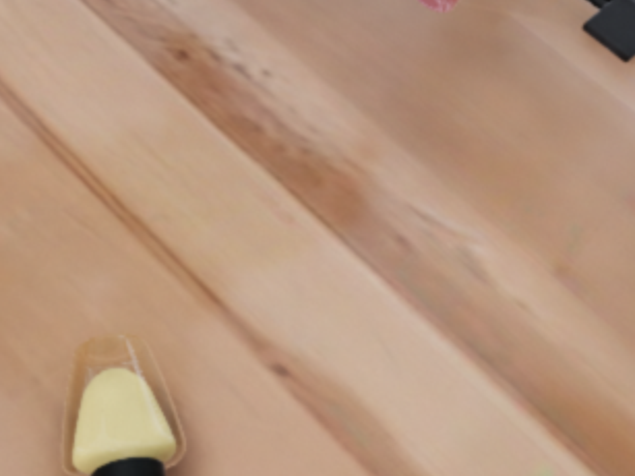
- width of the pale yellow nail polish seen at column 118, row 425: 2.3 centimetres
